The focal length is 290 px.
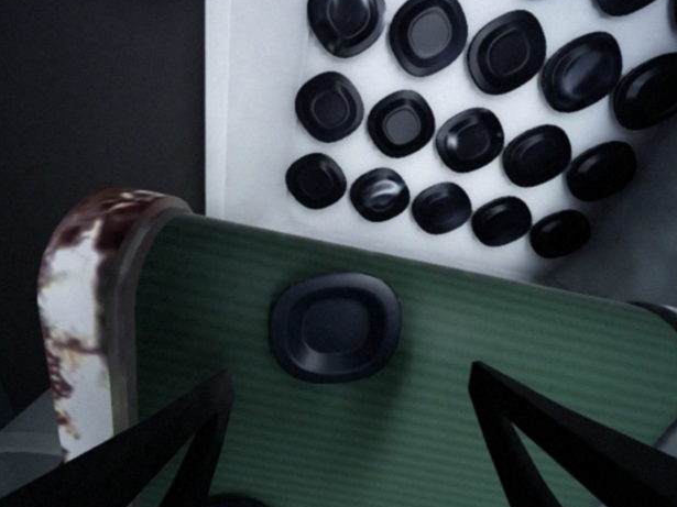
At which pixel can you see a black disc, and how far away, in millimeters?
(438, 18), 245 millimeters

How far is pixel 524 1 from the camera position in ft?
0.820

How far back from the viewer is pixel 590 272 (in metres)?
0.350

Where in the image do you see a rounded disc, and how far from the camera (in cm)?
[357,308], 13.8 cm

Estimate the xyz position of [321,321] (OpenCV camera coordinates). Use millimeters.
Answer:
(-8, 33, 141)

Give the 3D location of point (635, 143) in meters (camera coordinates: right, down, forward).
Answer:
(0.309, -0.115, 0.304)

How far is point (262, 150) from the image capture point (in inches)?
10.33

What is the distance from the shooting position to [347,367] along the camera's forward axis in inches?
5.74

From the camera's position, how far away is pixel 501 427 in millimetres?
92

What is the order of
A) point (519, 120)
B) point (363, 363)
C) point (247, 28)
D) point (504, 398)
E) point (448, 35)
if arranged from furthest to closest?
1. point (519, 120)
2. point (448, 35)
3. point (247, 28)
4. point (363, 363)
5. point (504, 398)

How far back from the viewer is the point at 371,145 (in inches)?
12.20

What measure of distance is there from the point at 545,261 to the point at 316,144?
323 mm

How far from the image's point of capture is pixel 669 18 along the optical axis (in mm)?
254

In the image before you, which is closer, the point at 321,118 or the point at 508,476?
the point at 508,476

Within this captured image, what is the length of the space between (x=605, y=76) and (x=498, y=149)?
0.328ft

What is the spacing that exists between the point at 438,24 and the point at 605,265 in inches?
12.52

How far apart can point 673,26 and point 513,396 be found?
0.386 meters

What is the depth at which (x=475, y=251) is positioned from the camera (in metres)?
0.370

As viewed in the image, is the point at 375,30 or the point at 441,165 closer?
the point at 375,30
